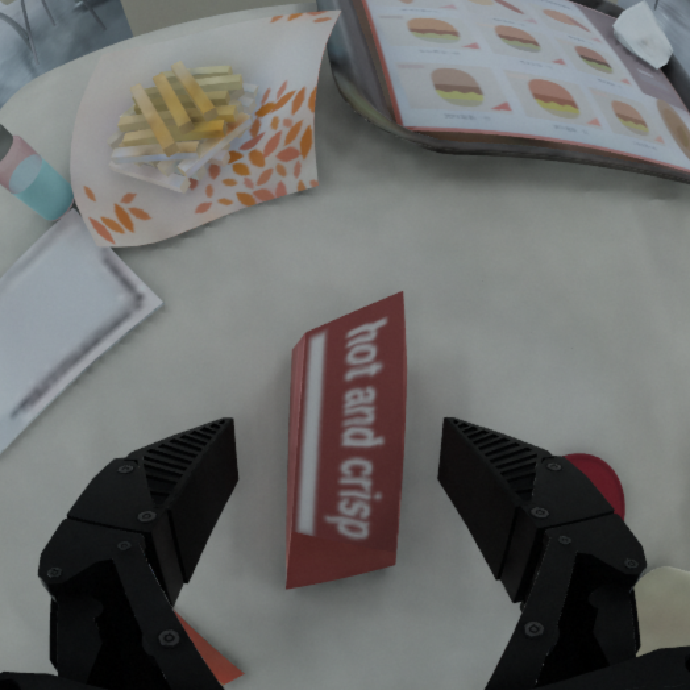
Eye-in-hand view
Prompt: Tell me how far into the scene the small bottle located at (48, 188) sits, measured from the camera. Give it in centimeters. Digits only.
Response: 16.6

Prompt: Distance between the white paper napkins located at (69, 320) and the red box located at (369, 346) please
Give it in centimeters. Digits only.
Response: 17.2

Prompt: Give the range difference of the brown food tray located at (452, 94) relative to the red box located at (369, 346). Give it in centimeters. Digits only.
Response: 7.1

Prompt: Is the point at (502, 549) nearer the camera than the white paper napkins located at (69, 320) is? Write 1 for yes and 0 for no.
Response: 1

